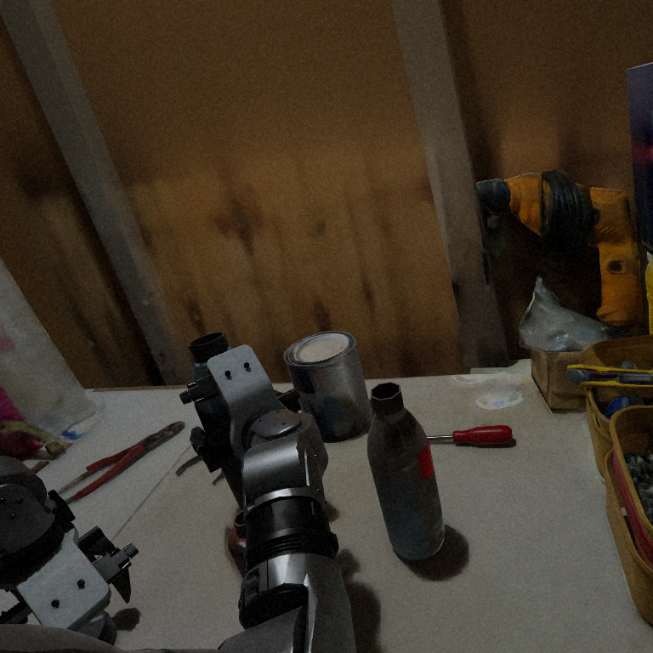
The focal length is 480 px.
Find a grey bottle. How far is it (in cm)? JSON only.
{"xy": [421, 536], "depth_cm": 48.4}
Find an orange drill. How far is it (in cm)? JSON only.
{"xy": [620, 245], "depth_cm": 65.8}
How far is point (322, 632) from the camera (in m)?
0.26
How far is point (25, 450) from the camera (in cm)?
78.7
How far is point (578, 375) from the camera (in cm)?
56.1
